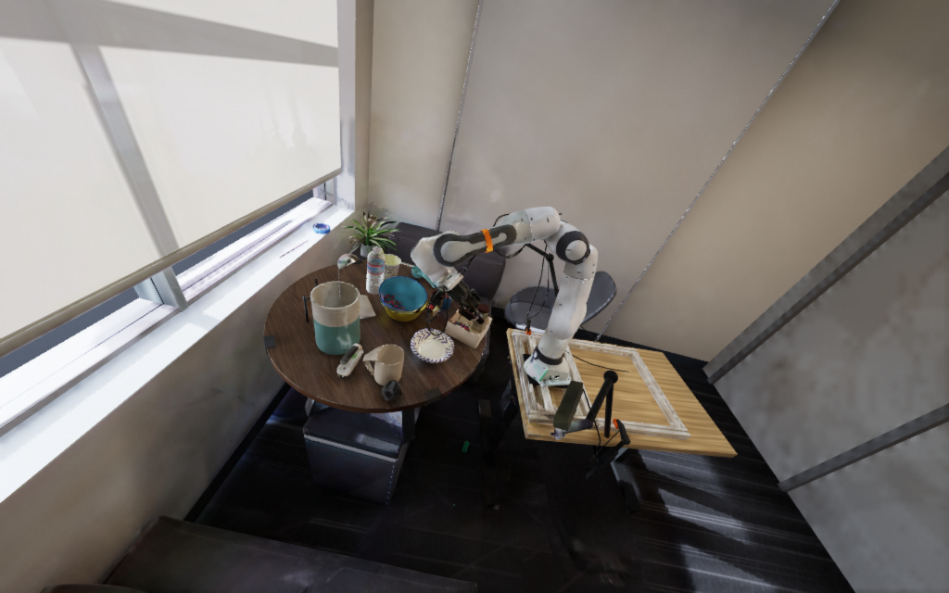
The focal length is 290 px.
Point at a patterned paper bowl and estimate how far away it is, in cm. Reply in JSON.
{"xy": [419, 346], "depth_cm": 102.0}
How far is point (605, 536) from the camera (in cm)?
162.2
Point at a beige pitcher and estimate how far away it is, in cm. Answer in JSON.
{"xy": [384, 357], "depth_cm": 89.3}
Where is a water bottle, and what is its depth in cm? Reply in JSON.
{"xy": [377, 272], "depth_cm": 112.0}
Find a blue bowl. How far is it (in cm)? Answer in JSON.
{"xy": [412, 298], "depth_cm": 116.1}
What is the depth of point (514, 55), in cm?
173.1
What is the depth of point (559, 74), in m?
1.764
